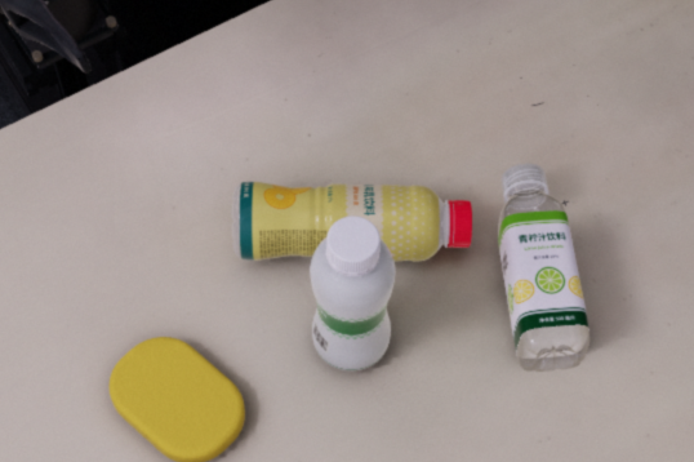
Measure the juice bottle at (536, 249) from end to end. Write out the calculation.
Physical size ≈ 16.6 cm
Edge pixels: (525, 179), (557, 369)
Apparent size = √((557 - 525)² + (369 - 179)²) = 193 px
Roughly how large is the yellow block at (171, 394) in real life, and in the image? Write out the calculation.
Physical size ≈ 11.4 cm
Edge pixels: (125, 353), (229, 446)
Apparent size = √((229 - 125)² + (446 - 353)²) = 140 px
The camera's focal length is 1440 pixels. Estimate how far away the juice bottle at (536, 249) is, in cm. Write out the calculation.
Distance from the camera = focal length × physical size / apparent size = 1440 × 16.6 / 193 = 123.9 cm
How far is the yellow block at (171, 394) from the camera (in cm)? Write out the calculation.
Distance from the camera = focal length × physical size / apparent size = 1440 × 11.4 / 140 = 117.3 cm
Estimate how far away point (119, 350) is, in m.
1.173
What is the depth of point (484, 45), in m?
1.339
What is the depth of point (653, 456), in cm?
118.2
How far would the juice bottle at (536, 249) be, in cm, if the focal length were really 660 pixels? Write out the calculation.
Distance from the camera = focal length × physical size / apparent size = 660 × 16.6 / 193 = 56.8 cm
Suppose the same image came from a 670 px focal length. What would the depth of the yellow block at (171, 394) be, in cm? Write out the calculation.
Distance from the camera = focal length × physical size / apparent size = 670 × 11.4 / 140 = 54.6 cm
